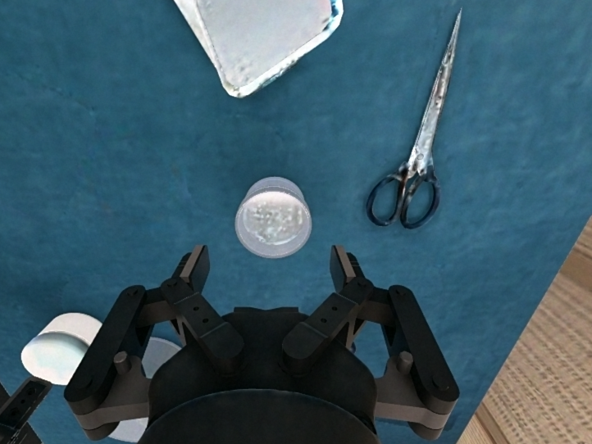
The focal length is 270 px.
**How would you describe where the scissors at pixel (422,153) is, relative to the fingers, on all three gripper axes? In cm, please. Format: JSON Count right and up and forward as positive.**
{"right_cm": 12.9, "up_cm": 5.6, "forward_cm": 6.7}

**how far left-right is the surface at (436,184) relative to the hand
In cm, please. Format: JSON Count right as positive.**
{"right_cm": 14.8}

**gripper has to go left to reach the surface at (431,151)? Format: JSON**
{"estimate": false}

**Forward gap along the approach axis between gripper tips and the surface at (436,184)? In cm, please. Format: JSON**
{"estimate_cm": 6.6}

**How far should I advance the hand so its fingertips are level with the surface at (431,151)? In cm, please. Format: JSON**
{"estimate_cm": 6.7}

